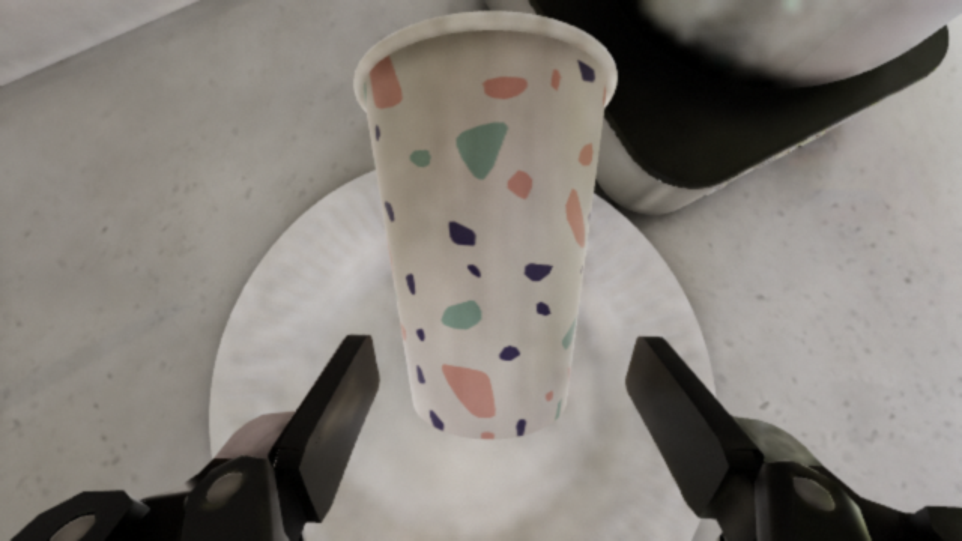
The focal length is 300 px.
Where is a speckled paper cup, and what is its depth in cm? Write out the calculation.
Position in the image: (459, 155)
Edges: (431, 425), (496, 10)
Size in the image = √((496 - 431)² + (425 - 10)²) = 420 px
True size ≈ 11.2 cm
Distance = focal length · true size / size in the image = 300 · 11.2 / 420 = 8.0 cm
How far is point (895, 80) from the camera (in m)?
0.136
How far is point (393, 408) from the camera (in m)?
0.145
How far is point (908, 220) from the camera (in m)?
0.165
